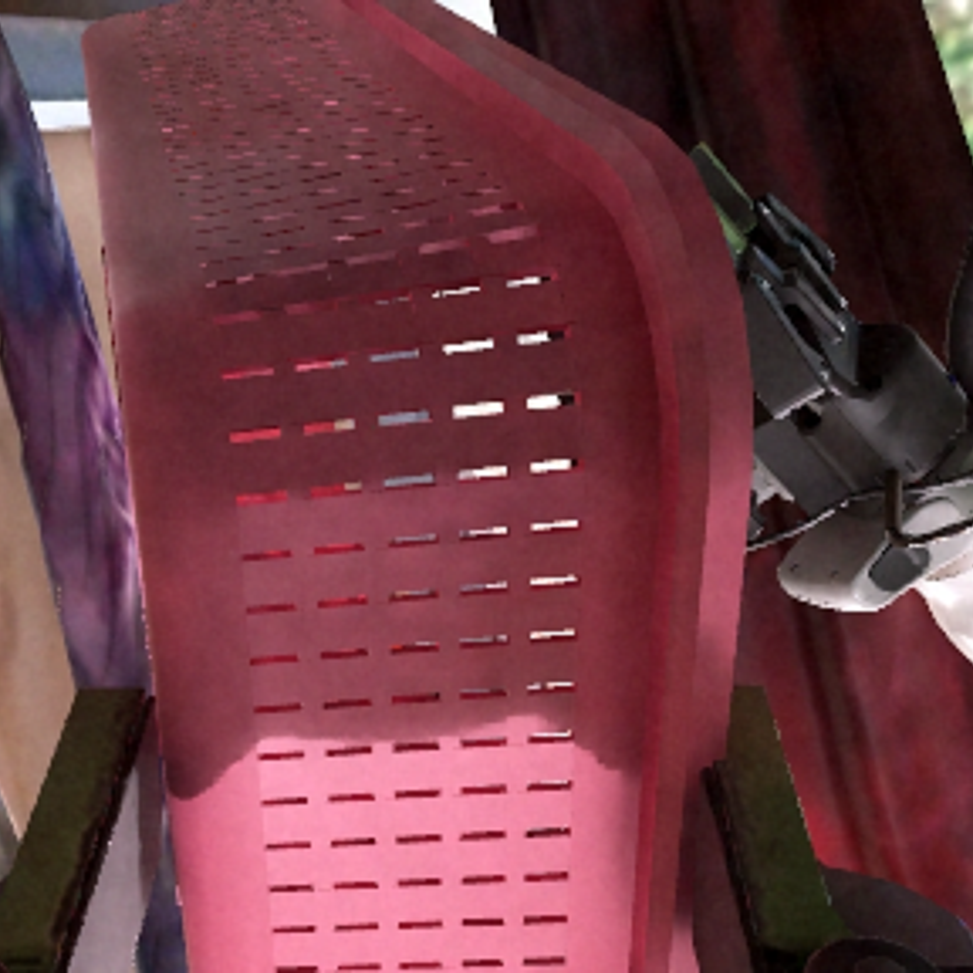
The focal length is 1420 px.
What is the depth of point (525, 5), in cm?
102.7
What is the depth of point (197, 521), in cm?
12.8
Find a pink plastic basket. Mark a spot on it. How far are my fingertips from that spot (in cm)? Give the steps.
Where the fingertips would meet: at (420, 749), depth ≈ 15.8 cm
Pink plastic basket: at (326, 701), depth ≈ 13.7 cm
Ahead = object depth - fingertip depth = 13.7 - 15.8 = -2.1 cm
Right of the fingertips ≈ -0.9 cm
Down from the fingertips ≈ -0.9 cm
Total distance = √(ahead² + right² + down²) = √((-2.1)² + (-0.9)² + (-0.9)²) = 2.5 cm
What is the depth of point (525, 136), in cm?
15.8
